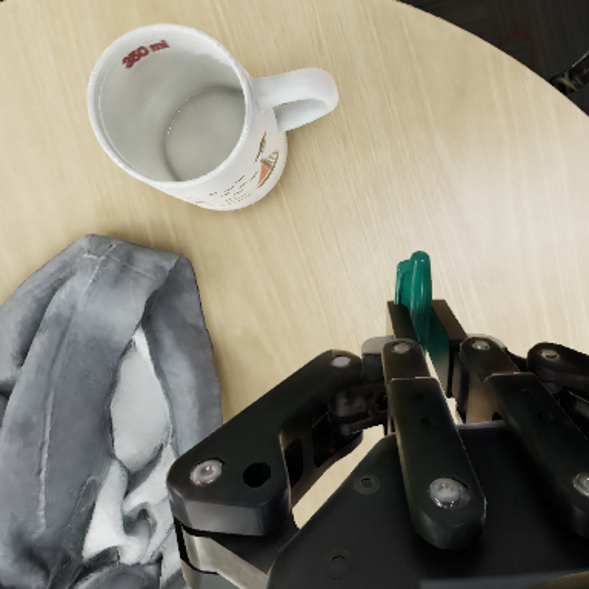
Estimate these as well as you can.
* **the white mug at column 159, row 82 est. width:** 86 millimetres
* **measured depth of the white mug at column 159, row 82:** 283 millimetres
